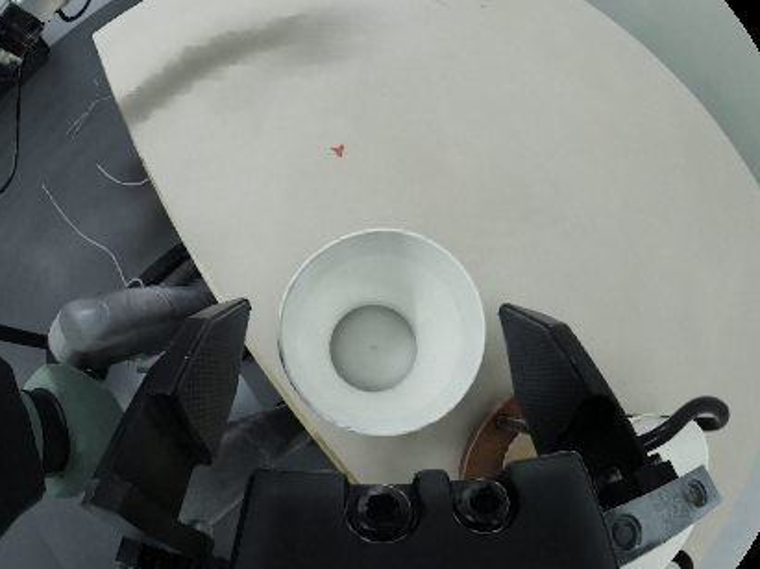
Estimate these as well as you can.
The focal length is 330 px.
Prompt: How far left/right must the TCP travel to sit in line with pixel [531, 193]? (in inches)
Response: 5.0 right

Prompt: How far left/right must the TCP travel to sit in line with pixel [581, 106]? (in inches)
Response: 8.9 right

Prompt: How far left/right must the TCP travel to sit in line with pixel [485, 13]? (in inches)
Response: 6.1 right

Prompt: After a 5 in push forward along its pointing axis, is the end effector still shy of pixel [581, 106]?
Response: yes

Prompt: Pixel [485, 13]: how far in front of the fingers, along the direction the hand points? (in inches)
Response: 13.7

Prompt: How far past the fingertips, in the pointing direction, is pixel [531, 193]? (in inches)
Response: 5.4

